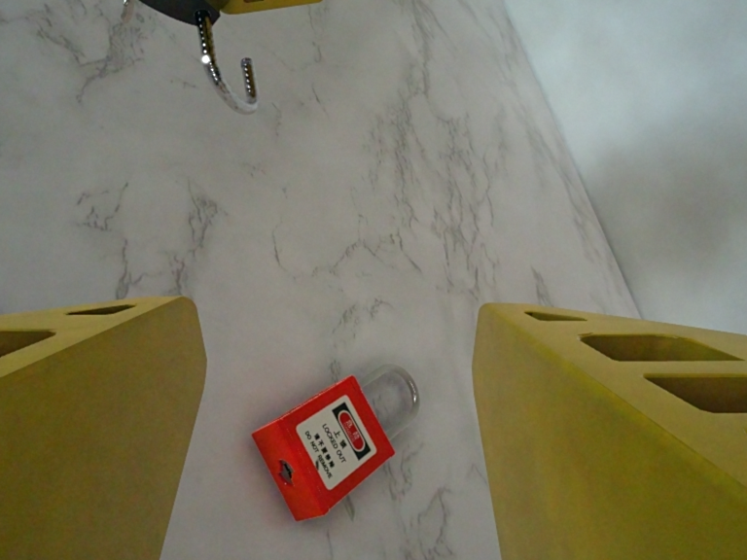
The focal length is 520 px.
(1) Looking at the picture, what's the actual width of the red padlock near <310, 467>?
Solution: about 3.9 cm
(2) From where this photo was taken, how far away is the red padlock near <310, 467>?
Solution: about 19.5 cm
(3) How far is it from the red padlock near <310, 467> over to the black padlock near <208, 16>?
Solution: about 16.2 cm
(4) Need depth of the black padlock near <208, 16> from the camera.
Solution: about 17.3 cm
